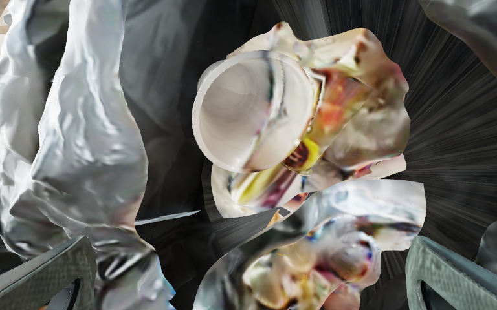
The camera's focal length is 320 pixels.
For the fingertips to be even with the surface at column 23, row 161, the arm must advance 107 mm.
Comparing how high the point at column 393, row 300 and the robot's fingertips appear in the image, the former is lower.
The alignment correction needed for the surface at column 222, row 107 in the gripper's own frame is 22 mm left and 15 mm down.
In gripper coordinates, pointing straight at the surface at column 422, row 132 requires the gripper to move down.
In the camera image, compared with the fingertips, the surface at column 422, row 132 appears higher.
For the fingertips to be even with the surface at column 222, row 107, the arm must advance 178 mm.
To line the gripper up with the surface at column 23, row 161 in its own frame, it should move 145 mm left and 28 mm down.
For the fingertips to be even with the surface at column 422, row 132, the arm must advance 234 mm.
